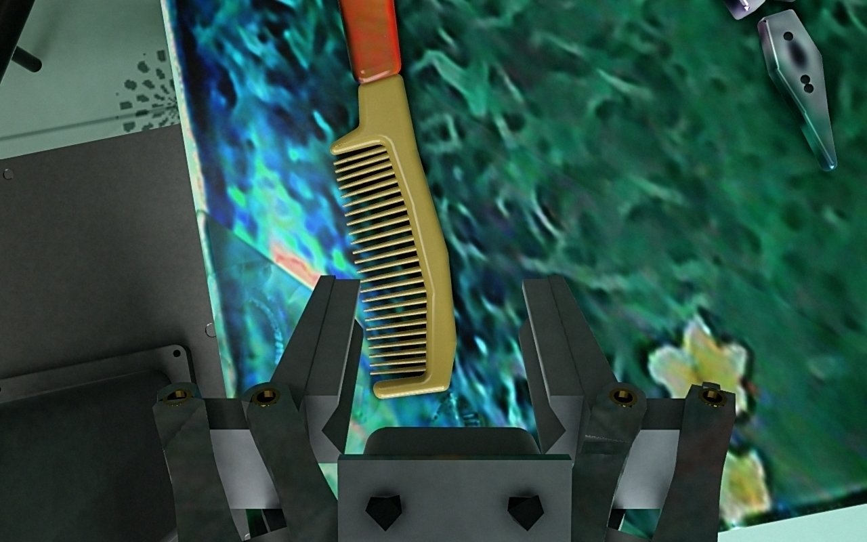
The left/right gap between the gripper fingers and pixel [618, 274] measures seventy-three millimetres to the right.
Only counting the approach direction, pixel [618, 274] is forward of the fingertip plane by fifty-eight millimetres.
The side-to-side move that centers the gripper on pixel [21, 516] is two hundred twenty-two millimetres to the left.
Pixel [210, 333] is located four hundred thirty-eight millimetres from the end effector's fingertips.
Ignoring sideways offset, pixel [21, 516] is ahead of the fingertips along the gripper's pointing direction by seventy-two millimetres.
